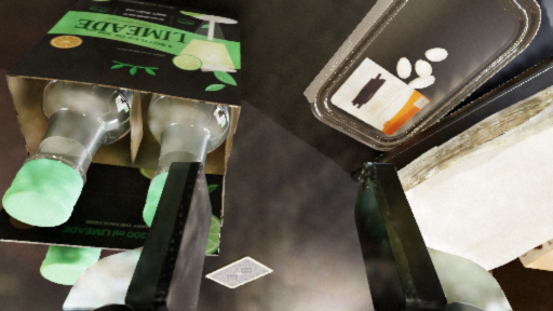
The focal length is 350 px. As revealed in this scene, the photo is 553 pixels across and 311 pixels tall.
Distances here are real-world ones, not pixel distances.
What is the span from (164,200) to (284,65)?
23.4 cm

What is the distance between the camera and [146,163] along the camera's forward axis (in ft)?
0.70

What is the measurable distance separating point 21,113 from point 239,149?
203mm

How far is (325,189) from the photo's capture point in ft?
1.35

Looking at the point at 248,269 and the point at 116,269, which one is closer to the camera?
the point at 116,269

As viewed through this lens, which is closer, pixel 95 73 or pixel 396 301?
pixel 396 301

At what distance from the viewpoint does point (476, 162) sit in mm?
274

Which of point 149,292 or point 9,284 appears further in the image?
point 9,284

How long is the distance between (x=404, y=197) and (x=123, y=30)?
0.655 feet

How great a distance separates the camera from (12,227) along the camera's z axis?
0.540ft

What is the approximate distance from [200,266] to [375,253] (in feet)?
0.14

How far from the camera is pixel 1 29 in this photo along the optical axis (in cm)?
25.6

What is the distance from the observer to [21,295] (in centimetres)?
55.3

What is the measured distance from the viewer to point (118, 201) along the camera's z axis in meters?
0.19

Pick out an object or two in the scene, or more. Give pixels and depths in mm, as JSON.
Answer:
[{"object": "single playing card", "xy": [246, 266], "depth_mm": 528}]

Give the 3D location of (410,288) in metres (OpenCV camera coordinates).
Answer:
(0.023, 0.023, 0.060)

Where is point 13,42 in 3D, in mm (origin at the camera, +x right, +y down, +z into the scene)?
(-201, -86, 264)

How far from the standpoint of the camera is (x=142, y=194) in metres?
0.20
